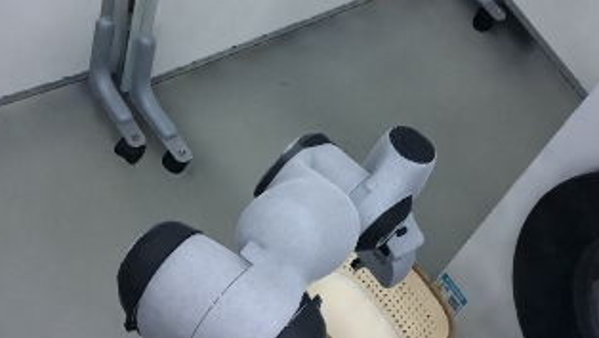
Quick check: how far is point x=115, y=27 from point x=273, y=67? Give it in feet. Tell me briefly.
~1.4ft
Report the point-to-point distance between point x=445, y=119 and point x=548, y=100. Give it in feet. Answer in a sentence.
It comes to 1.0ft.
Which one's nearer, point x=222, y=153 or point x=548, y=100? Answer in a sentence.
Point x=222, y=153 is closest.
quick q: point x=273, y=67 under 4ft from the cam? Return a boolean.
false
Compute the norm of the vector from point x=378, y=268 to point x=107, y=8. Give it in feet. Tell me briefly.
Around 2.3ft.
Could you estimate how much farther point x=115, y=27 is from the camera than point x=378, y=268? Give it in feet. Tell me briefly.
Something like 1.0ft.
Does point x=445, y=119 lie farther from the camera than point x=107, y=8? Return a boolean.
true
